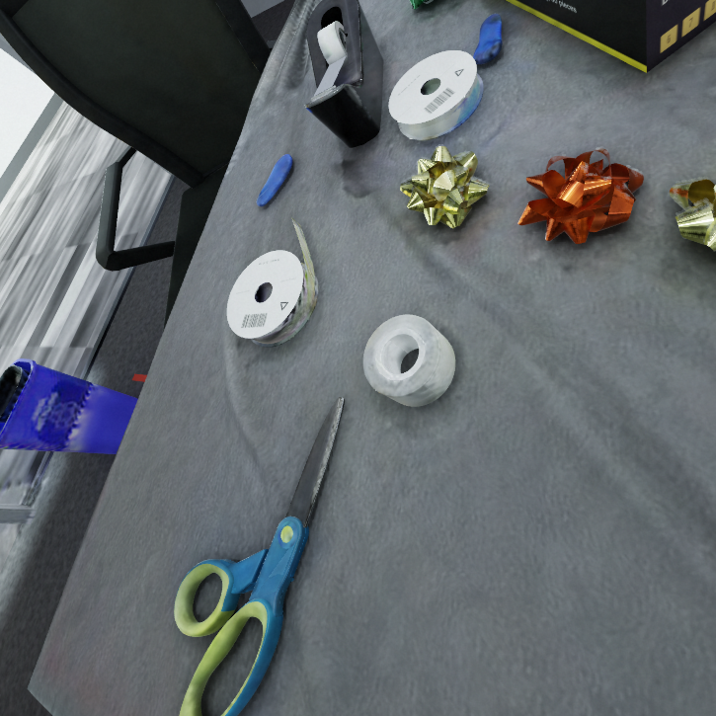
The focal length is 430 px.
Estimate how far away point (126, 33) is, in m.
0.85
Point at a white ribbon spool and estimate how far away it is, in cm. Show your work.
Position in the image: (281, 280)
Edge pixels: (240, 336), (311, 257)
Apparent size = sqrt((311 - 240)**2 + (336 - 257)**2) = 106 px
Real size ~ 8.7 cm
Depth = focal length * real size / apparent size = 430 * 8.7 / 106 = 35.3 cm
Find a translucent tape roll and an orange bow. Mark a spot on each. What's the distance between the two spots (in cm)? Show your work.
Translucent tape roll: at (408, 330), depth ~ 27.2 cm
Orange bow: at (602, 189), depth ~ 25.0 cm
Offset across the image ~ 13.9 cm
Depth offset = 27.2 - 25.0 = 2.2 cm
Straight-line distance = sqrt(offset across the image**2 + depth offset**2) = sqrt(13.9**2 + 2.2**2) = 14.1 cm
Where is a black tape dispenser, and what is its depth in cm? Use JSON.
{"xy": [349, 89], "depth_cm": 36.2}
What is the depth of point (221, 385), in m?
0.37
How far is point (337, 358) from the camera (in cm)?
32.5
